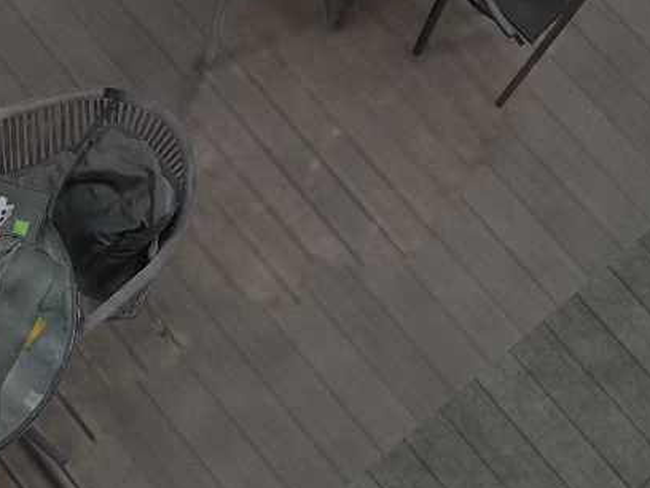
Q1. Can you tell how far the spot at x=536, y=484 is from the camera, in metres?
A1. 3.84 meters

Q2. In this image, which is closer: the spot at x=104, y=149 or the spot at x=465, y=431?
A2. the spot at x=104, y=149

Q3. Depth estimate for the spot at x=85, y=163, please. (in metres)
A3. 3.19 meters

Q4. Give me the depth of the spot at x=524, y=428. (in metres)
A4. 3.89 meters

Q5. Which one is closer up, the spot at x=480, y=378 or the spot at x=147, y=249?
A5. the spot at x=147, y=249

